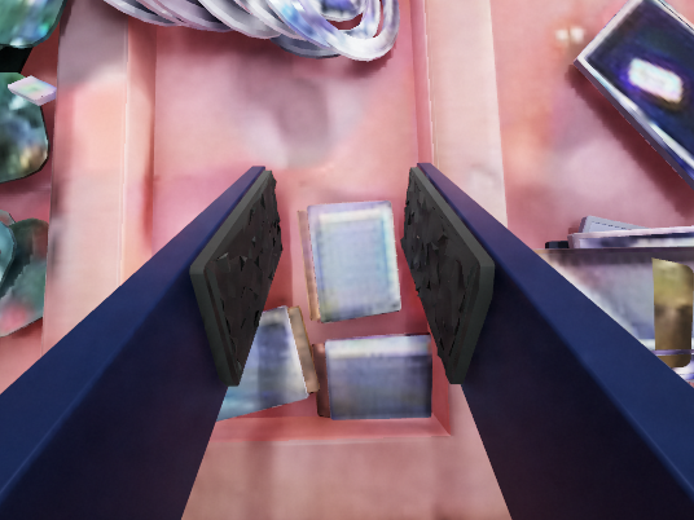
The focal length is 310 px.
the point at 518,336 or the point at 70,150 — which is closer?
the point at 518,336

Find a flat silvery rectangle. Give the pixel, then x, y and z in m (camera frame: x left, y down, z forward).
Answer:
(671, 326), at (-0.089, 0.018, 0.088)

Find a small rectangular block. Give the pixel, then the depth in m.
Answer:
(356, 260), 0.100 m

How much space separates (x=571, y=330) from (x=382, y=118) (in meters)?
0.096

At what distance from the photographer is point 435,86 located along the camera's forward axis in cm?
9.5

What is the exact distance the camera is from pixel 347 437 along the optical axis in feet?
0.283

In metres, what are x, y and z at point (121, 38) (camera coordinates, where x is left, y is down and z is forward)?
(0.070, -0.069, 0.096)

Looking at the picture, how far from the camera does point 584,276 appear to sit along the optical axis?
89mm

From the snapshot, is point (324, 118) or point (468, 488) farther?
point (324, 118)

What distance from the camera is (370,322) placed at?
0.102 meters

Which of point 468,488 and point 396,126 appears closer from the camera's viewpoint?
point 468,488

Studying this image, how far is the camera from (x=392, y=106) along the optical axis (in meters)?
0.109

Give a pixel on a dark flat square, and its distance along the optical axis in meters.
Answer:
[682,105], 0.101 meters

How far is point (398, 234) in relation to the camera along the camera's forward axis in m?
0.105

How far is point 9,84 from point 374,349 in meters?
0.139

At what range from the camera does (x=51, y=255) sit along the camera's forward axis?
89 millimetres

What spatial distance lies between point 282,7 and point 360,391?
0.112 metres

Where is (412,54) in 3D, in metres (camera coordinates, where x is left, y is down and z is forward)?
(-0.023, -0.072, 0.111)

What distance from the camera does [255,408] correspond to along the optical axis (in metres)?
0.096

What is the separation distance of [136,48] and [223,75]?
2.6cm
